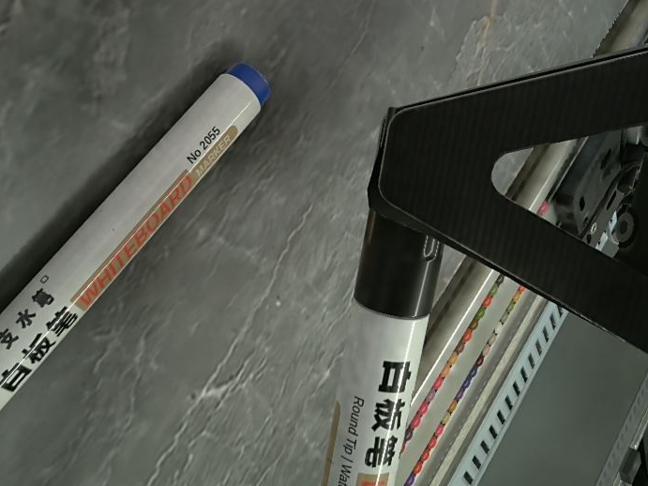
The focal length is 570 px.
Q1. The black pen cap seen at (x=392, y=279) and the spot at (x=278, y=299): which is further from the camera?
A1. spot at (x=278, y=299)

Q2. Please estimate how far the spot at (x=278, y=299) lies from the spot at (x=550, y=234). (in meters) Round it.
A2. 0.12

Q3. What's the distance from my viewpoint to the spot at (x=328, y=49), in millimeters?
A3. 181

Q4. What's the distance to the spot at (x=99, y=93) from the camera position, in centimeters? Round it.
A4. 13

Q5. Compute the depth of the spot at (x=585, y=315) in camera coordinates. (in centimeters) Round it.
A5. 9

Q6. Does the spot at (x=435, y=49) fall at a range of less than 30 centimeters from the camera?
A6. Yep

